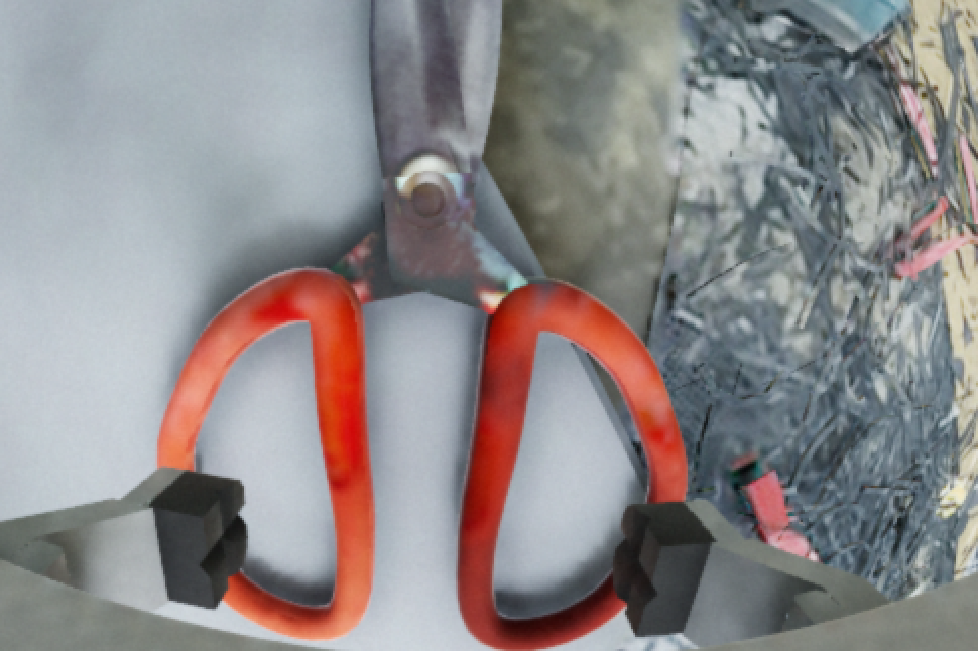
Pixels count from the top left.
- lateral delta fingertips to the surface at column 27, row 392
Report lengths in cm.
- left by 13.1 centimeters
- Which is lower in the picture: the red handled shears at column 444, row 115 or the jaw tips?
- the jaw tips
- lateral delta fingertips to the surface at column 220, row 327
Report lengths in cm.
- left by 5.0 centimeters
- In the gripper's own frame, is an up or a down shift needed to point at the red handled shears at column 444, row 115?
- up
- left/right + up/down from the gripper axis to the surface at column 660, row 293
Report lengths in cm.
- right by 7.8 centimeters, then up by 3.1 centimeters
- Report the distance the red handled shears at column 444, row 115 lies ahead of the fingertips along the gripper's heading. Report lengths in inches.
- ~1.5 inches
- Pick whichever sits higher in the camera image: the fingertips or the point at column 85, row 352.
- the point at column 85, row 352
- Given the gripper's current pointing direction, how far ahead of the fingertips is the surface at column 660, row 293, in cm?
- ~10.1 centimeters
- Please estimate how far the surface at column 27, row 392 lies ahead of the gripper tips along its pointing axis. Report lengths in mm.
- ~49 millimeters
